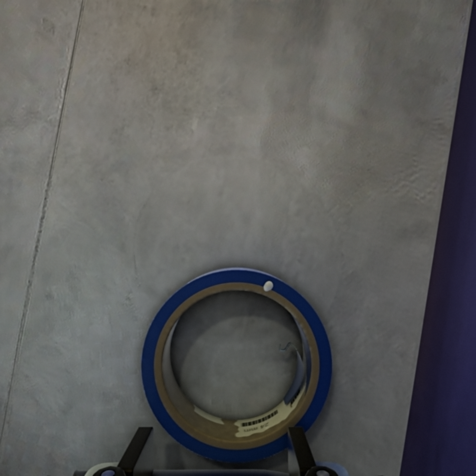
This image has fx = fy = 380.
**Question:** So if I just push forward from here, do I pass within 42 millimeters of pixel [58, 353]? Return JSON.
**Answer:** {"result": false}

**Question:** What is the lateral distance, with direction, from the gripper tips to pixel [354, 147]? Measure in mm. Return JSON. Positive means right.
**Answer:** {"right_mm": 75}

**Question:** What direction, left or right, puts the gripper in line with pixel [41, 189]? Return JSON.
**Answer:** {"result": "left"}

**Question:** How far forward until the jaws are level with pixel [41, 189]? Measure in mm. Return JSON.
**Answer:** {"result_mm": 24}

